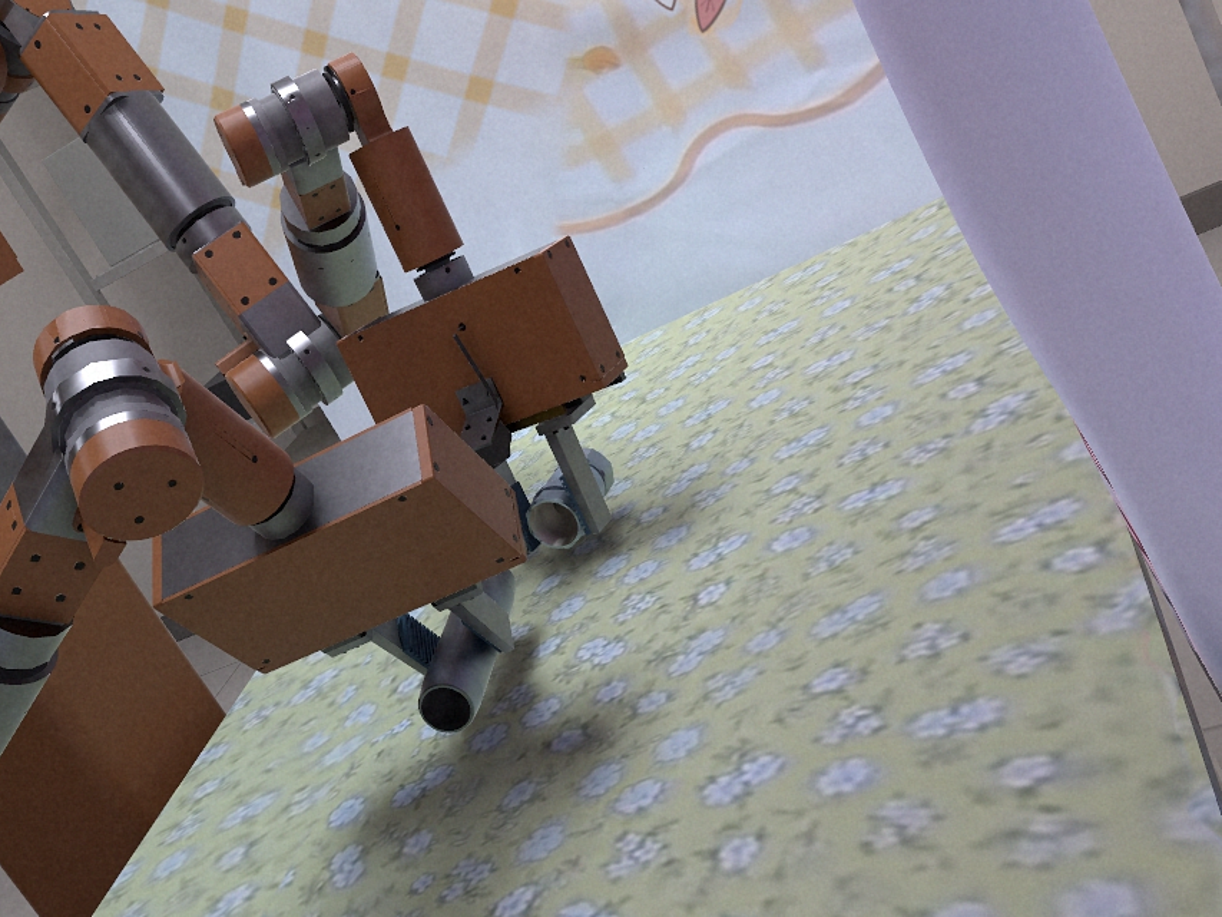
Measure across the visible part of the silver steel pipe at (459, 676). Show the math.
Actual size ≈ 3.1 cm
Edges: (429, 665), (486, 687)
Size in the image = √((486 − 429)² + (687 − 665)²) = 61 px
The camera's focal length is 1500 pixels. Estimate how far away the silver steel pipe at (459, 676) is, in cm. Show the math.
Depth = focal length × actual size ÷ size in the image = 1500 × 3.1 ÷ 61 = 76.2 cm
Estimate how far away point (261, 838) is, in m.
0.84
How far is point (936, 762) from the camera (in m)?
0.58
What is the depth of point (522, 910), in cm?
64.2
